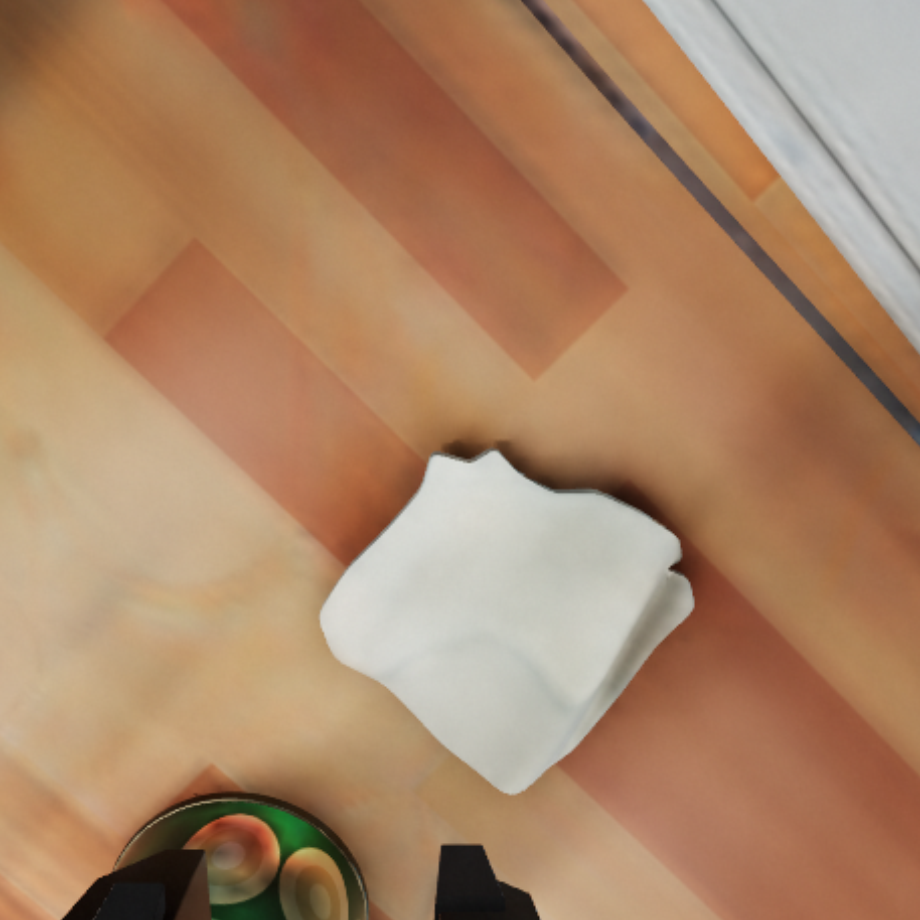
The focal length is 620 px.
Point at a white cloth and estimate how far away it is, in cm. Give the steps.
Location: (520, 602)
Edges: (413, 714), (596, 489)
Span in the image = sqrt((596 - 413)^2 + (714 - 489)^2) = 290 px
Actual span ≈ 6.7 cm
Depth = focal length * actual span / span in the image = 620 * 6.7 / 290 = 14.3 cm
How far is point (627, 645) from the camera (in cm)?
13.9
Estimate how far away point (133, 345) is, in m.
0.135
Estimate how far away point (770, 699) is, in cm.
14.6
